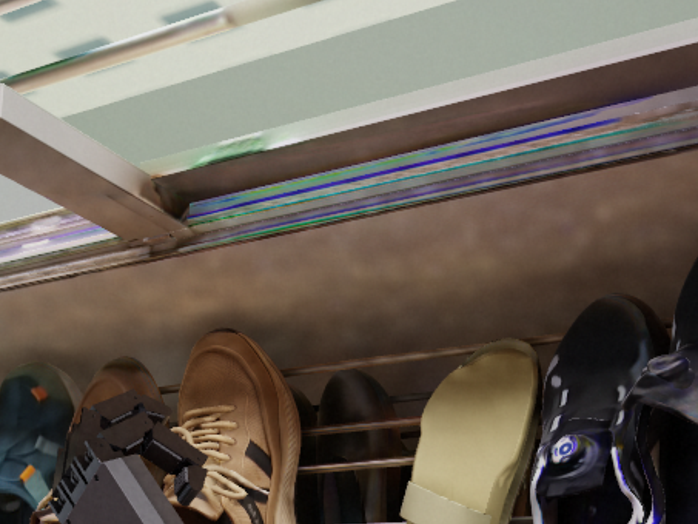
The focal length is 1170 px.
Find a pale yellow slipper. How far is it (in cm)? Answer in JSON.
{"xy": [459, 518], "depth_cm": 92.7}
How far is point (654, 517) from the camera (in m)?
0.854
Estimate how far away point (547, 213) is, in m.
0.873
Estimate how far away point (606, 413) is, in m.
0.897
